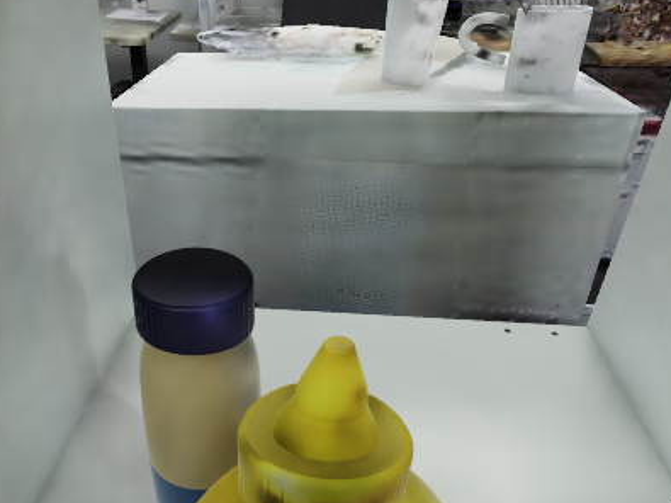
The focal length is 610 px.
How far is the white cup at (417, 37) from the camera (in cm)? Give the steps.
Actual size ≈ 5.4 cm
Endpoints: (385, 34), (438, 39)
Size in pixels = √((438 - 385)² + (39 - 34)²) = 53 px
Distance = focal length × actual size / size in pixels = 610 × 5.4 / 53 = 62.2 cm
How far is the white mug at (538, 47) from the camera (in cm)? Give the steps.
Actual size ≈ 6.5 cm
Endpoints: (511, 42), (580, 55)
Size in pixels = √((580 - 511)² + (55 - 42)²) = 70 px
Distance = focal length × actual size / size in pixels = 610 × 6.5 / 70 = 56.6 cm
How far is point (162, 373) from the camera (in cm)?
18.6
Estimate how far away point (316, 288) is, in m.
0.672
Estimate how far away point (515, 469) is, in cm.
33.5
